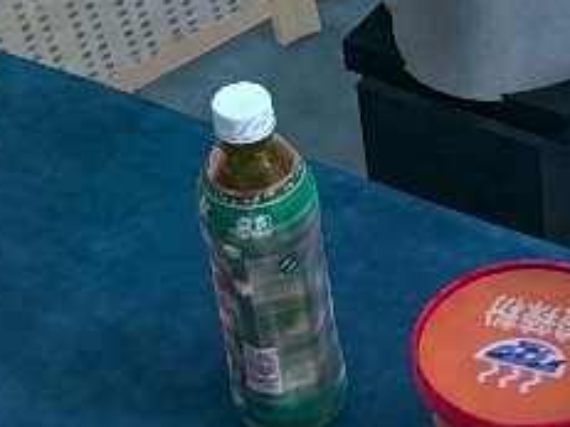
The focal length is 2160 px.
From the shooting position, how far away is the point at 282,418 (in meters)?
1.17

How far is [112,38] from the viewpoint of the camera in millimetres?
2591

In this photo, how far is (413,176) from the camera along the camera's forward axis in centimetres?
144.3

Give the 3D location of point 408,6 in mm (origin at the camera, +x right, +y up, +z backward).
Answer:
(79, 132, -1376)

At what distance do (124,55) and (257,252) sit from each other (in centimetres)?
155.2

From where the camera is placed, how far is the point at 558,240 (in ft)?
4.66

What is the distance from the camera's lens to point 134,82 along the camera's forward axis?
264.6 cm

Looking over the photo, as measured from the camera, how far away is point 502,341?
3.489 feet

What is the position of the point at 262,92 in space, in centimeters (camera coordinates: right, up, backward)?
(-1.1, 6.0, -106.7)

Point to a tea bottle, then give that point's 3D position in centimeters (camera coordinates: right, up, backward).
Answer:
[262,299], at (-1.1, -4.5, -111.6)

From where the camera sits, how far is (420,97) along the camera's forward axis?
140.1 cm

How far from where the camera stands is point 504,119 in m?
1.37
